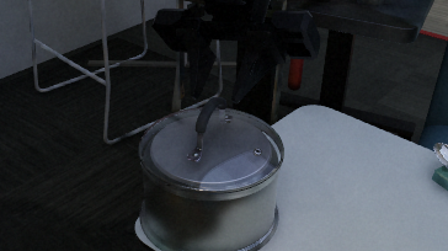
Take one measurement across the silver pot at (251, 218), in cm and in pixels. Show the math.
Real size ≈ 17.0 cm
Opposite edges: (139, 215), (279, 218)
Size in pixels = √((279 - 139)² + (218 - 215)²) = 140 px
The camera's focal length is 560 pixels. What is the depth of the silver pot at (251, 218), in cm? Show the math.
Distance = focal length · real size / size in pixels = 560 · 17.0 / 140 = 68.0 cm
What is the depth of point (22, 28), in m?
2.293
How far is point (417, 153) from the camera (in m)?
0.819
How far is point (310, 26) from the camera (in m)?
0.580
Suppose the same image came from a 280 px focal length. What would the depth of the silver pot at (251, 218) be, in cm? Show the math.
Distance = focal length · real size / size in pixels = 280 · 17.0 / 140 = 34.0 cm
